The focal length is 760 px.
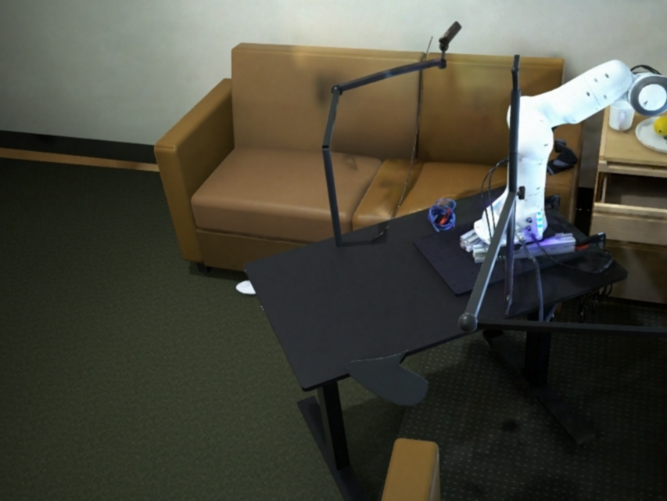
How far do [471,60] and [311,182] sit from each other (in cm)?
85.0

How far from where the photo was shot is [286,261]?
2.398m

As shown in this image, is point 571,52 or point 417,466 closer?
point 417,466

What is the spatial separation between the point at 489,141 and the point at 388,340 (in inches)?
57.56

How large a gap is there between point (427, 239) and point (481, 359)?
78.9 centimetres

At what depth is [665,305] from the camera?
121.75 inches

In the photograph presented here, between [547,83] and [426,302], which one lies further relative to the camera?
[547,83]

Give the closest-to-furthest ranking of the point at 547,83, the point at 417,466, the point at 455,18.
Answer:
1. the point at 417,466
2. the point at 547,83
3. the point at 455,18

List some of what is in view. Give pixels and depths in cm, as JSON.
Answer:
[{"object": "wooden furniture", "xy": [631, 168], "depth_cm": 269.7}]

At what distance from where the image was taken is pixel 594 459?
8.347 feet

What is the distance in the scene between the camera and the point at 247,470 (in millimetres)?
2694

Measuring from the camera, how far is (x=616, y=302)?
10.299 ft

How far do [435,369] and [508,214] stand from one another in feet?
4.250

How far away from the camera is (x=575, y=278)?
2.190m

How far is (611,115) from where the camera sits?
282.5 centimetres

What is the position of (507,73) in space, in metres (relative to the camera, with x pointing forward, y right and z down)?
(3.125, 0.723, -0.738)

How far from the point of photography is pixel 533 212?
87.34 inches

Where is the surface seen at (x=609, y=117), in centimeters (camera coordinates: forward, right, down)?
(285.4, 105.5, -50.7)
